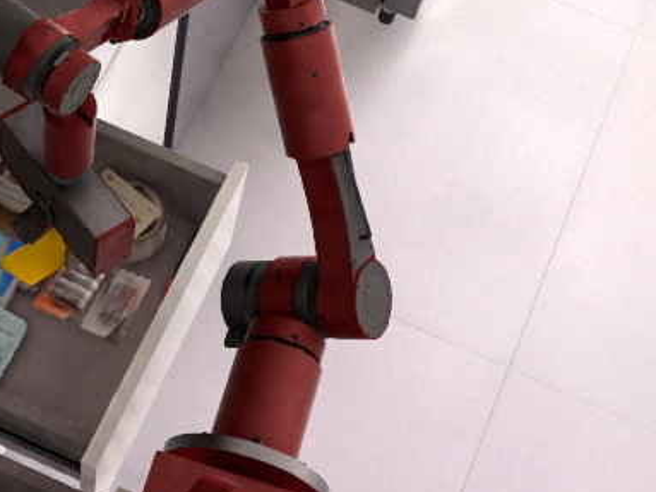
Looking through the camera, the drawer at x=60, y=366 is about one hundred seventy-five centimetres away.
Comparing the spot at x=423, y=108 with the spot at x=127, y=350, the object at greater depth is the spot at x=423, y=108.
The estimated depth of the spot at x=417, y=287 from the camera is two hundred eighty-one centimetres.
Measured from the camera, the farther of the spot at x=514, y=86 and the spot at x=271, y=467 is the spot at x=514, y=86.
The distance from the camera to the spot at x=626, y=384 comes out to two hundred seventy-nine centimetres.
